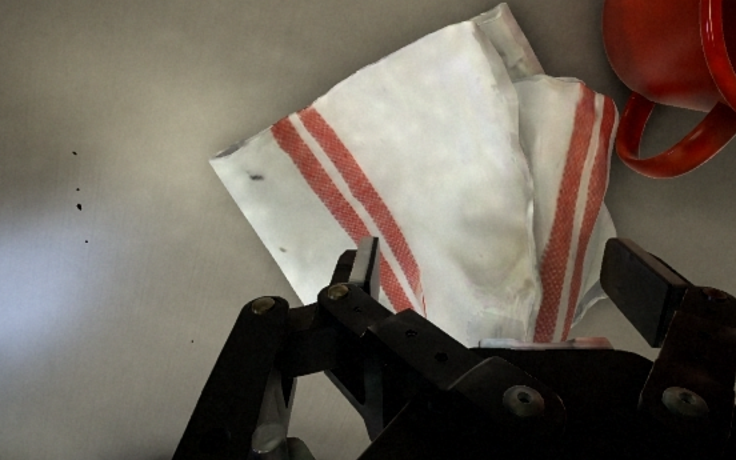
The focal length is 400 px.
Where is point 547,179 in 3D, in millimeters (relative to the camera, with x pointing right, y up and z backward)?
(69, 20, -147)

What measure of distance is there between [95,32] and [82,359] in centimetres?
19.5

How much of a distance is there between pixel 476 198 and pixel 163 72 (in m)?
0.158

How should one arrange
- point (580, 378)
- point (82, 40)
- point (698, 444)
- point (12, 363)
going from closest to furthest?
point (698, 444)
point (580, 378)
point (82, 40)
point (12, 363)

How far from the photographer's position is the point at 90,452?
0.307m

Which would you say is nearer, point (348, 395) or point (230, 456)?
point (230, 456)

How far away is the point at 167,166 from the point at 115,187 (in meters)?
0.032

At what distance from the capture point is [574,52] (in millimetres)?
167

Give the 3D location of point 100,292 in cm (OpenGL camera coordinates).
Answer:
(-15.2, -3.5, -25.2)

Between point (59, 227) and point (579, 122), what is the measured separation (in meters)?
0.267

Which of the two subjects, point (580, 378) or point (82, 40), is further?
point (82, 40)

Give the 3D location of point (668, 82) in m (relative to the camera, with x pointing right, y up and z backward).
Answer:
(0.106, 0.052, -0.129)

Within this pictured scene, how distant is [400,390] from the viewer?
0.094 meters

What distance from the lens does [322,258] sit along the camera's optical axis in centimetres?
20.7

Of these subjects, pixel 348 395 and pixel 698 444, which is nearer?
pixel 698 444

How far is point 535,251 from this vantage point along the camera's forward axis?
0.137 meters

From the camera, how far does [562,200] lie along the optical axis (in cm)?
14.8

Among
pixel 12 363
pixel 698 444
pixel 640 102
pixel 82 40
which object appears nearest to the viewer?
pixel 698 444

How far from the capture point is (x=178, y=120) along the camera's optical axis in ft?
0.673

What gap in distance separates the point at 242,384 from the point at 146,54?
0.177 metres

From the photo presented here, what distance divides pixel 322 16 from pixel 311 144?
0.058 m

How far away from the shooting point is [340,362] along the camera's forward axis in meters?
0.111

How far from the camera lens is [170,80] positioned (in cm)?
19.8
